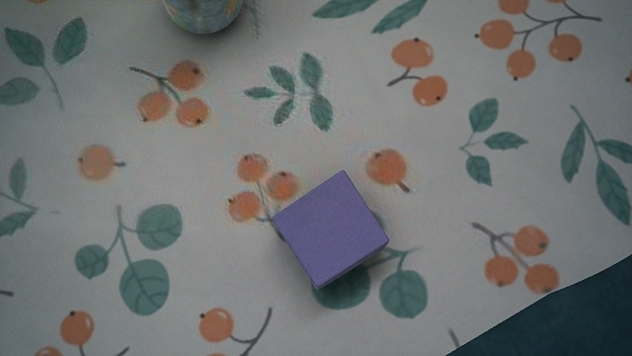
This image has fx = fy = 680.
In camera coordinates, the purple cube at x=326, y=212 has a depth of sixteen inches.
Looking through the camera, pixel x=142, y=265 is about eighteen inches away.
The estimated depth of pixel x=228, y=184 from the camera is eighteen inches.
